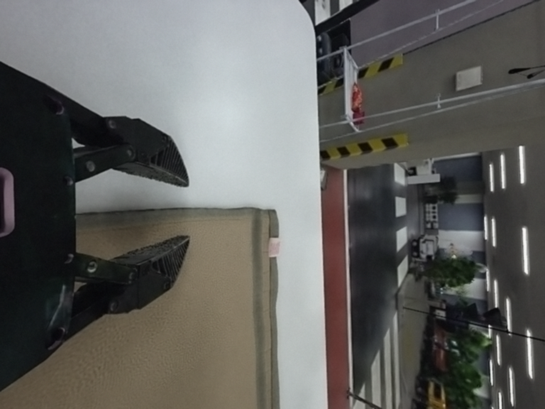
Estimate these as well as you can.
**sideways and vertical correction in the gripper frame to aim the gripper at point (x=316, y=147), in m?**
Go 0.155 metres to the right and 0.129 metres up.

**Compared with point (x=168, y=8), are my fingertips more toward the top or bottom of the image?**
The fingertips are nearer the bottom of the image than point (x=168, y=8).

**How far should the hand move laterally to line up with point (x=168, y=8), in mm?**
26 millimetres to the left, more or less.

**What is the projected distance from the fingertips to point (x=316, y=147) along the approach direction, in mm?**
Point (x=316, y=147): 272 millimetres.

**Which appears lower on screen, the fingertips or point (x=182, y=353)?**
In the image, point (x=182, y=353) appears lower than the fingertips.

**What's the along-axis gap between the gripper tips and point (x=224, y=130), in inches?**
Looks like 2.8 inches.

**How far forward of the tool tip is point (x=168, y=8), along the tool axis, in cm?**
I'd say 1.5 centimetres.

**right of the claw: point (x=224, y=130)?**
yes

